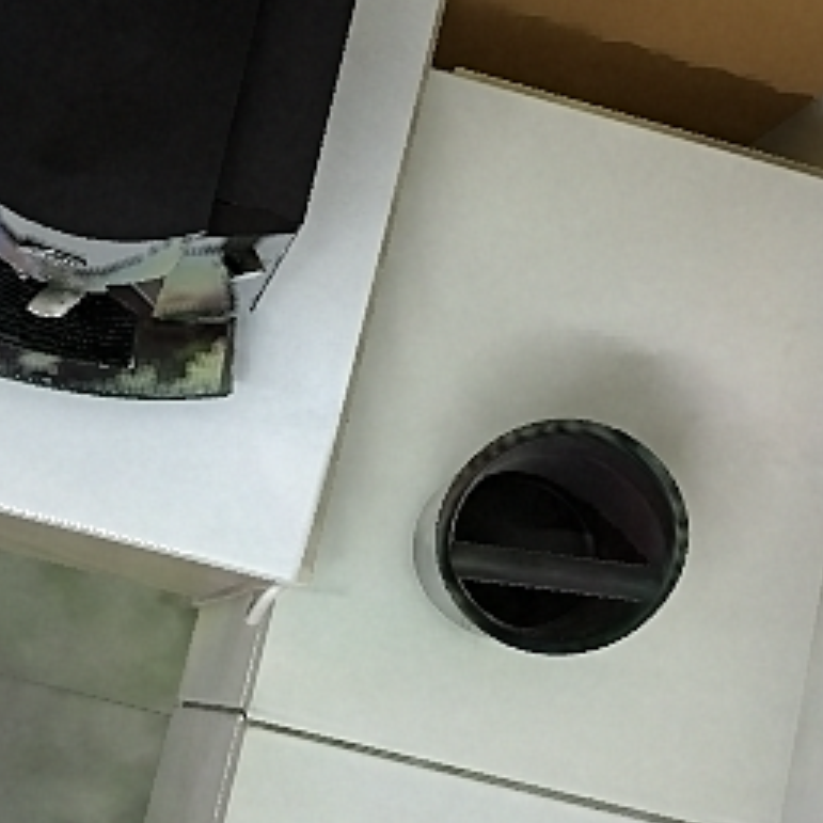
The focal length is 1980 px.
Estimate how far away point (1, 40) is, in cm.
114.1
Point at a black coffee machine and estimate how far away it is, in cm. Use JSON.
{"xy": [180, 59], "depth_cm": 115.7}
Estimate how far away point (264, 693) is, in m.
1.566
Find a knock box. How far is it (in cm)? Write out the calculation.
Pixel: (606, 536)
Endpoints: (436, 537), (687, 537)
Size in pixels = 687 - 436 = 251 px
Actual size ~ 19.1 cm
Depth = focal length * actual size / size in pixels = 1980 * 19.1 / 251 = 150.7 cm
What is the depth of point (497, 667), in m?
1.603
